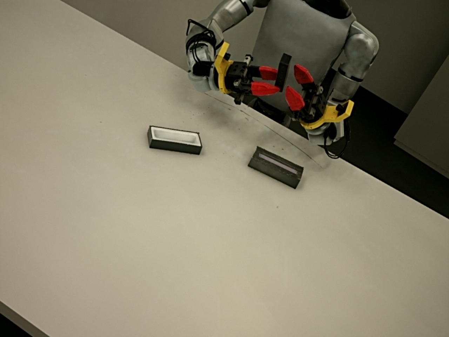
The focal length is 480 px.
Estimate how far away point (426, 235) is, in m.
1.050
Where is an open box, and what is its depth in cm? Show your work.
Location: (189, 146)
Opposite edges: (147, 136), (201, 144)
Span in pixels = √((201 − 147)² + (144 − 136)²) = 55 px
Actual span ≈ 11.1 cm
Depth = focal length × actual span / span in pixels = 480 × 11.1 / 55 = 96.9 cm
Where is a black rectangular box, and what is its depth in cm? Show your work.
Location: (289, 171)
Opposite edges: (252, 155), (300, 178)
Span in pixels = √((300 − 252)² + (178 − 155)²) = 53 px
Actual span ≈ 11.2 cm
Depth = focal length × actual span / span in pixels = 480 × 11.2 / 53 = 101.4 cm
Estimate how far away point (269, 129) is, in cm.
118.0
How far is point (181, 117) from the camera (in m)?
1.084
